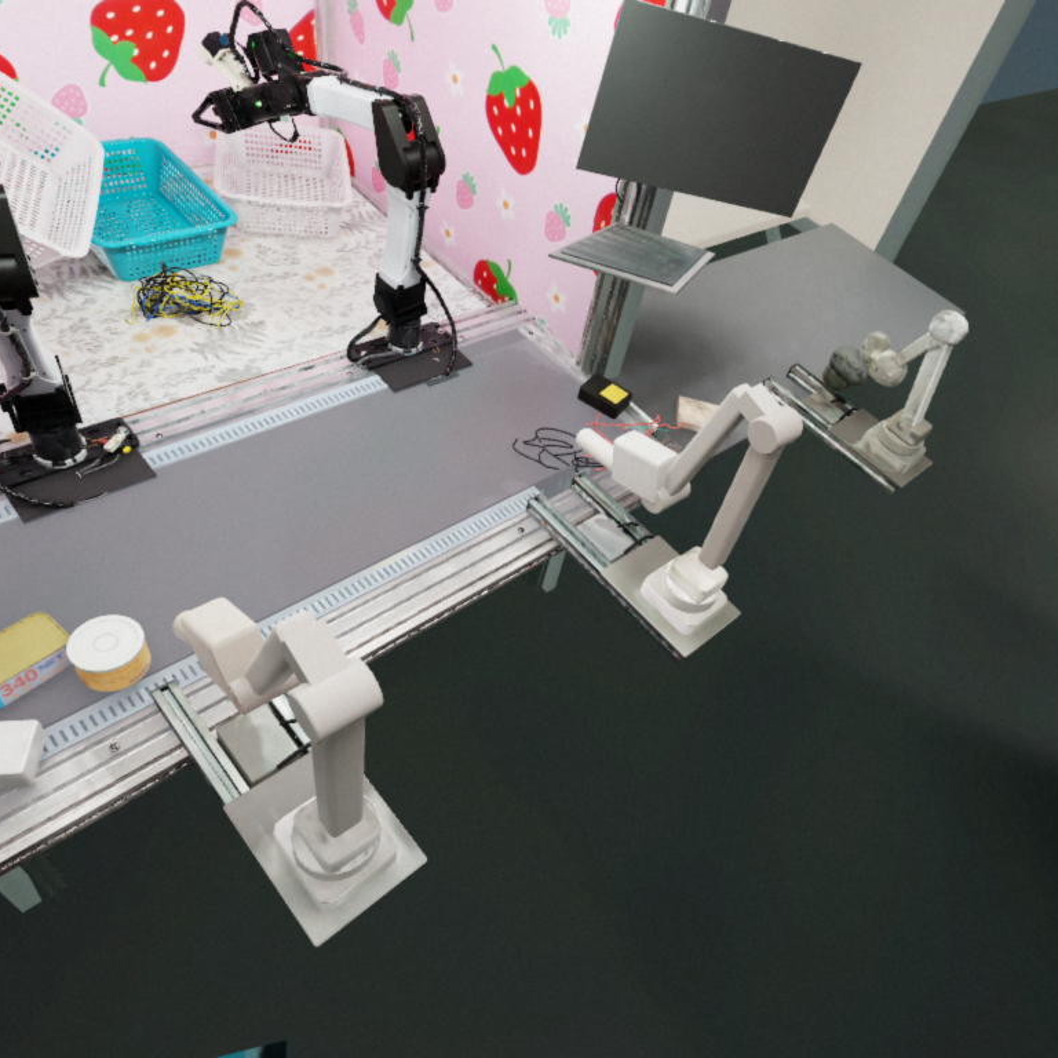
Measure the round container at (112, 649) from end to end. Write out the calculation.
Real span ≈ 9.6 cm
Edge pixels: (93, 618), (127, 687)
Span in pixels = √((127 - 93)² + (687 - 618)²) = 77 px
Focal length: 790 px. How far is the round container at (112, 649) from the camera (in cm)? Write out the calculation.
Depth = focal length × real span / span in pixels = 790 × 9.6 / 77 = 98.5 cm
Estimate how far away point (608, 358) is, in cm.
165.1
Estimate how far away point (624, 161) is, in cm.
124.7
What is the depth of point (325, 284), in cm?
165.6
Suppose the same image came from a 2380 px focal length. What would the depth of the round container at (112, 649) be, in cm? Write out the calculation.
Depth = focal length × real span / span in pixels = 2380 × 9.6 / 77 = 296.7 cm
